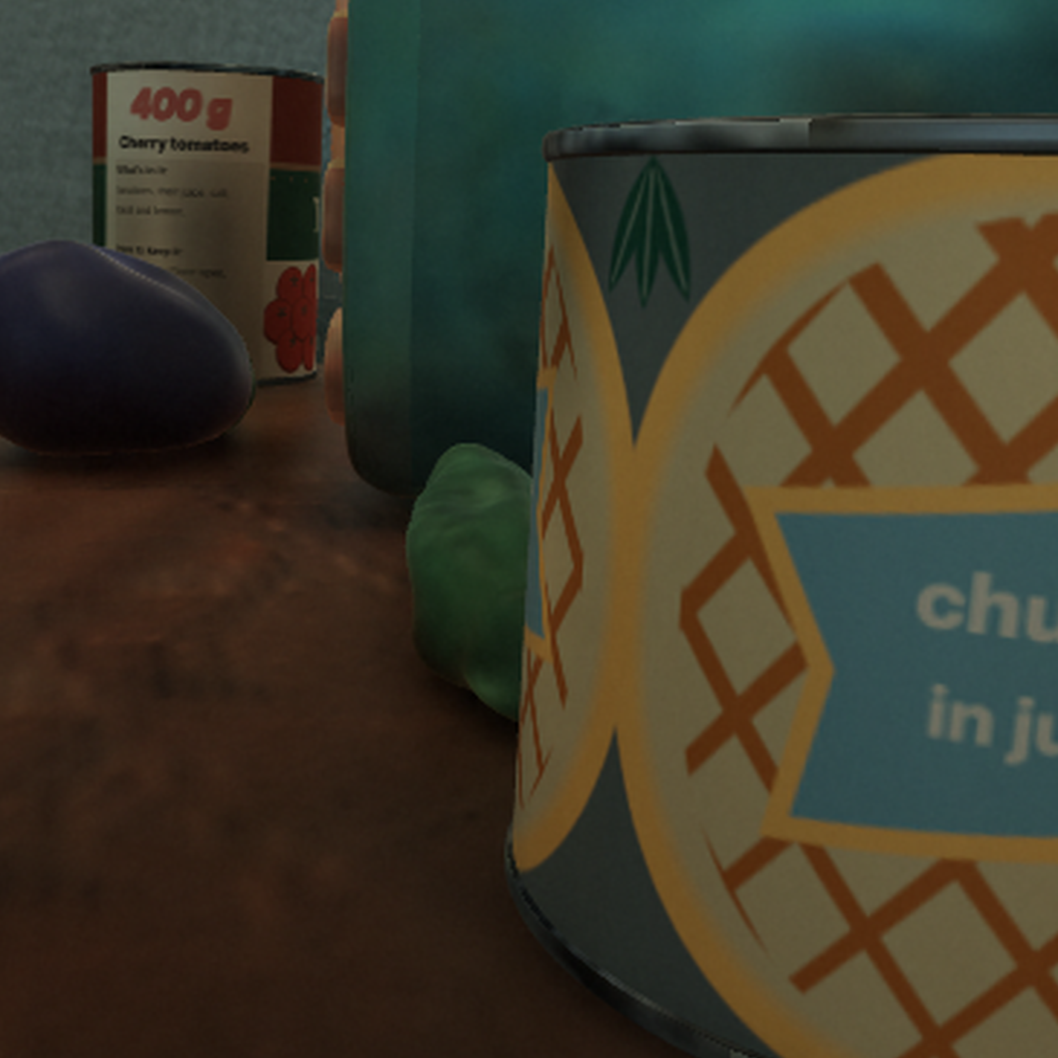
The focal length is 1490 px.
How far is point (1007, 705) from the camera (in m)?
0.075
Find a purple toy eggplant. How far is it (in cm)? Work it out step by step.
Location: (50, 317)
Edge pixels: (98, 247), (98, 455)
Apparent size = 455 - 247 = 208 px
Real size ≈ 3.9 cm
Distance from the camera = focal length · real size / apparent size = 1490 · 3.9 / 208 = 27.9 cm
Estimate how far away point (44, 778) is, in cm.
12.6
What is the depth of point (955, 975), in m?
0.078
